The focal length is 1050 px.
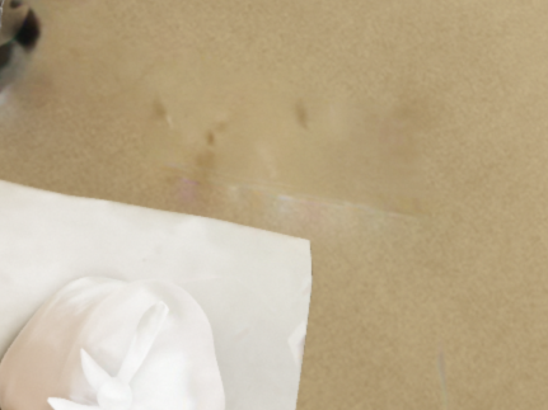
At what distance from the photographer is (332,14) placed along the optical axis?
4.076ft

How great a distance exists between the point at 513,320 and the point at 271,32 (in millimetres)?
426

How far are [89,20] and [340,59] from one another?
0.958 feet

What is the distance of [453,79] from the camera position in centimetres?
126.5

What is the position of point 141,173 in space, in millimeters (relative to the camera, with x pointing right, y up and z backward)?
(-143, 34, -1127)

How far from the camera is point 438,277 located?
1.194 meters

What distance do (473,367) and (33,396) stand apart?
0.552 m

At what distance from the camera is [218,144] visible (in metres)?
1.161

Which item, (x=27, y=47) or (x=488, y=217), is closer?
(x=27, y=47)

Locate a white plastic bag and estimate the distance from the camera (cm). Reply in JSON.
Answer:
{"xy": [113, 359], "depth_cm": 79.8}

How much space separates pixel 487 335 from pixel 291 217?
10.09 inches

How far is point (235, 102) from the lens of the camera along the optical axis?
3.869ft

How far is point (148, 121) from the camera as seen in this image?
1.144 metres

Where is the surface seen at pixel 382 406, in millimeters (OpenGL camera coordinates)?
(115, -217, -1136)

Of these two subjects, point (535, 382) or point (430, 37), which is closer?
point (535, 382)

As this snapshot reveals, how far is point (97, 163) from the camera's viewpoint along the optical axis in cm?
111.6

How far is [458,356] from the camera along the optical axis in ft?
3.859

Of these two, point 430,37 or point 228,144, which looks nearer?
point 228,144
